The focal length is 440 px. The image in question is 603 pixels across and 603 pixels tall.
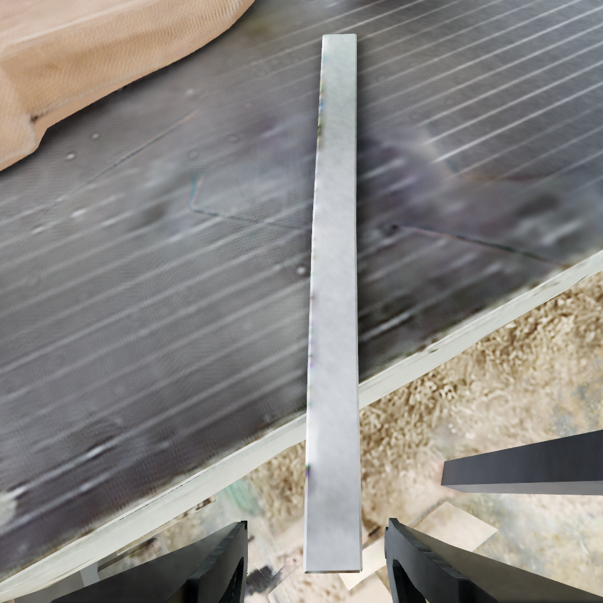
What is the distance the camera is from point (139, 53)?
9.32 inches

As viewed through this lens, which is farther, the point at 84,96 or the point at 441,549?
the point at 84,96

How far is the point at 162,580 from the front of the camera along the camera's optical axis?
0.085 m

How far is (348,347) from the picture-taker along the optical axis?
0.589ft

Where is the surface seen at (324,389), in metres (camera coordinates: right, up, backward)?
(0.009, -0.035, -0.173)

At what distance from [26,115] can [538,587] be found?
0.881 feet

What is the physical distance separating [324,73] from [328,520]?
0.226 metres

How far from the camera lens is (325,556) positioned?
0.151m

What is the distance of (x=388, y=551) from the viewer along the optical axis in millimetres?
141

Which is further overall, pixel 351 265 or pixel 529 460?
pixel 529 460

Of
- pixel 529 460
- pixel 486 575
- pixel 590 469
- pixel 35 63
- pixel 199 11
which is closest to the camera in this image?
pixel 486 575

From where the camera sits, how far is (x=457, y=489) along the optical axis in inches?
39.01

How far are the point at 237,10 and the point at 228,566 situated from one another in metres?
0.293

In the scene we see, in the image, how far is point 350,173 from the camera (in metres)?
0.216

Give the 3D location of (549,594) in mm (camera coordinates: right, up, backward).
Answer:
(44, -52, -78)

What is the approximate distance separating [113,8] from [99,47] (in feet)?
0.068

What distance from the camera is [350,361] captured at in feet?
0.582

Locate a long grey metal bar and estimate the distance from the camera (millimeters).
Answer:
[330,287], 190 millimeters
